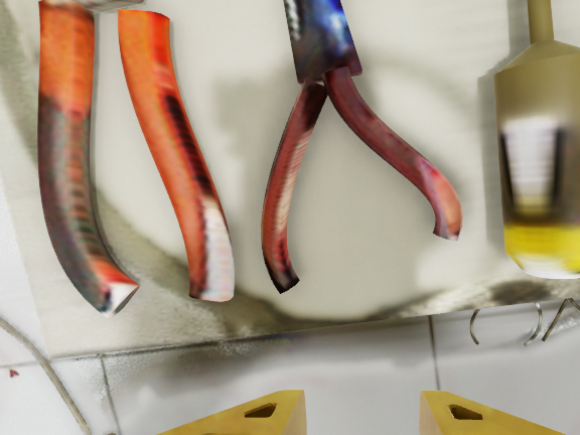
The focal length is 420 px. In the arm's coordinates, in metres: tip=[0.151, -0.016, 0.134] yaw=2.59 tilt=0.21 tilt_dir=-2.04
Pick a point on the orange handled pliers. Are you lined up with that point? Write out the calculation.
Orange handled pliers: pixel (63, 212)
Where the gripper would land: (363, 274)
Error right in the picture ≈ -0.128 m
Error up in the picture ≈ 0.032 m
Picture right, in the arm's axes = (cos(yaw), sin(yaw)) = (cos(2.59), sin(2.59)) = (-0.852, 0.524)
Picture up, in the arm's axes = (-sin(yaw), cos(yaw)) = (-0.524, -0.852)
Move = error right × picture right + error up × picture up = -0.128 × (-0.852, 0.524) + 0.032 × (-0.524, -0.852) = (0.092, -0.094) m
New position = tip + move = (0.151, -0.016) + (0.092, -0.094) = (0.243, -0.110) m
Length of the move = √(0.092² + (-0.094)²) = 0.132 m
Lined up (within 0.02 m)? 0.132 ≥ 0.02, so no
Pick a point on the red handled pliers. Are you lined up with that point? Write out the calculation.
Red handled pliers: pixel (335, 50)
Where the gripper would land: (363, 274)
Error right in the picture ≈ -0.010 m
Error up in the picture ≈ 0.095 m
Picture right, in the arm's axes = (cos(yaw), sin(yaw)) = (cos(2.59), sin(2.59)) = (-0.852, 0.524)
Picture up, in the arm's axes = (-sin(yaw), cos(yaw)) = (-0.524, -0.852)
Move = error right × picture right + error up × picture up = -0.010 × (-0.852, 0.524) + 0.095 × (-0.524, -0.852) = (-0.041, -0.086) m
New position = tip + move = (0.151, -0.016) + (-0.041, -0.086) = (0.110, -0.102) m
Length of the move = √((-0.041)² + (-0.086)²) = 0.095 m
Lined up (within 0.02 m)? 0.095 ≥ 0.02, so no
